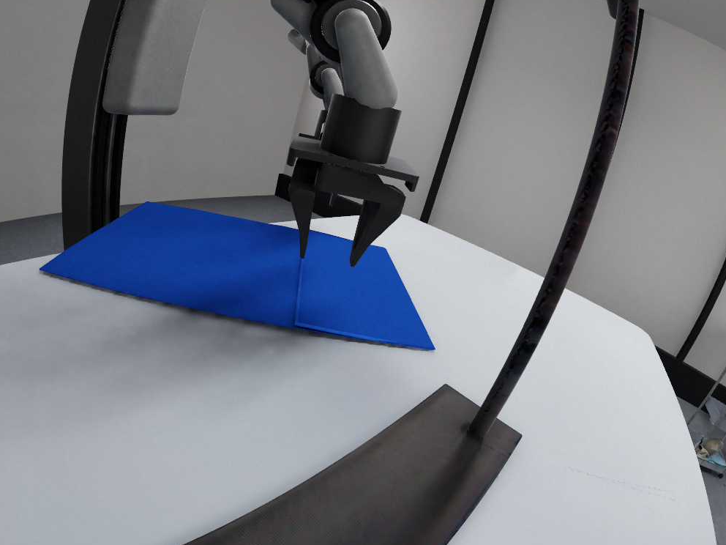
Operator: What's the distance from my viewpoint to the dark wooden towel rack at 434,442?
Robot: 223 mm
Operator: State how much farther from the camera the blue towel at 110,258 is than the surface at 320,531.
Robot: 184 mm
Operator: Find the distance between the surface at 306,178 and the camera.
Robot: 266 mm
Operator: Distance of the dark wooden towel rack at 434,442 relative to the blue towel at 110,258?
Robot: 386 mm
